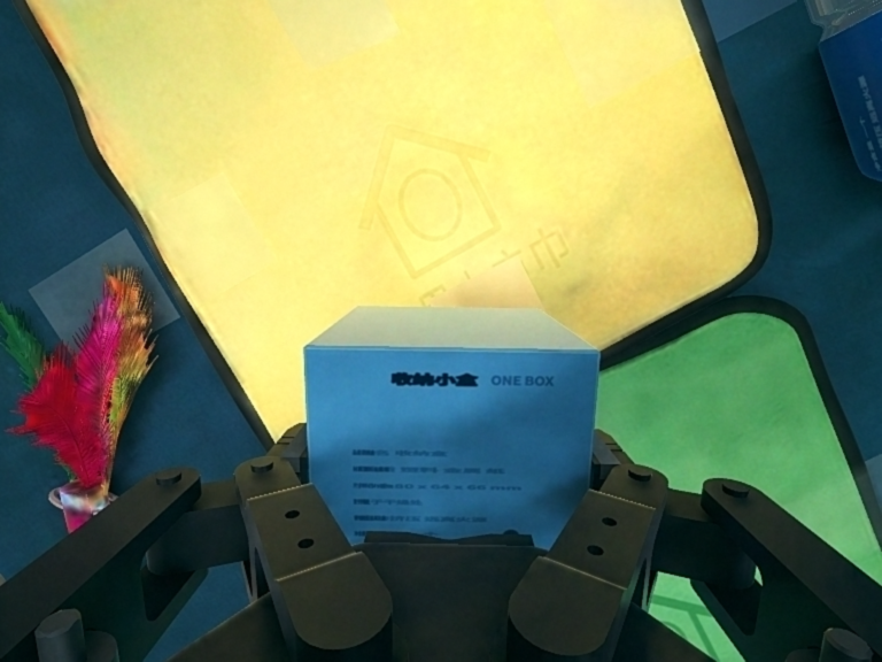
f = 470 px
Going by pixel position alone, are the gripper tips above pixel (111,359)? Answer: Nope.
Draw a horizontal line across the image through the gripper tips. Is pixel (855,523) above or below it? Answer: Below.
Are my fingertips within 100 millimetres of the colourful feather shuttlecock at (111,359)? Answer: Nope.
